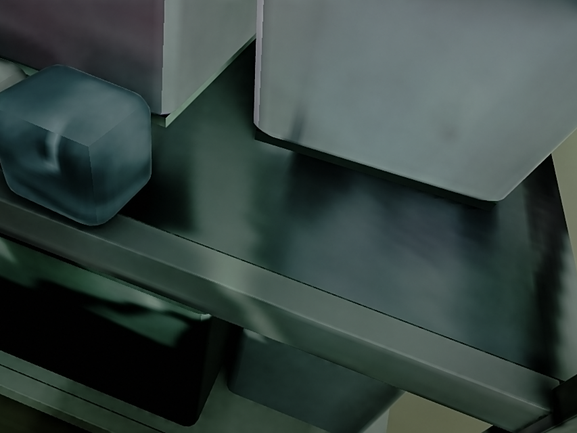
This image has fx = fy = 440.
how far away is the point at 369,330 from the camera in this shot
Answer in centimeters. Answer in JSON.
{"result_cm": 36.9}
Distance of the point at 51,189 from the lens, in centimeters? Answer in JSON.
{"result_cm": 35.0}
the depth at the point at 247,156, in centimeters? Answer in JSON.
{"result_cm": 49.0}
